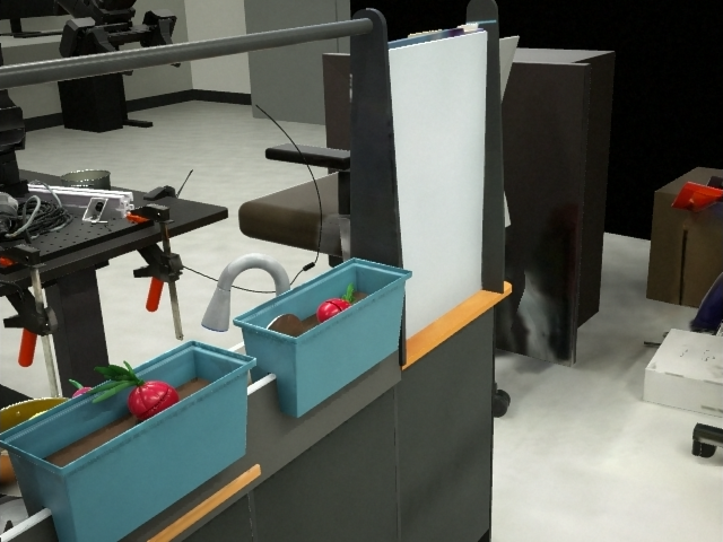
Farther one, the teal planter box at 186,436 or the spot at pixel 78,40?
The spot at pixel 78,40 sits farther back.
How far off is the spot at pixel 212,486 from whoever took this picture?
Roughly 100.5 cm from the viewpoint.
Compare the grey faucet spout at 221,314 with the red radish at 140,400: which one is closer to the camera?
That's the red radish.
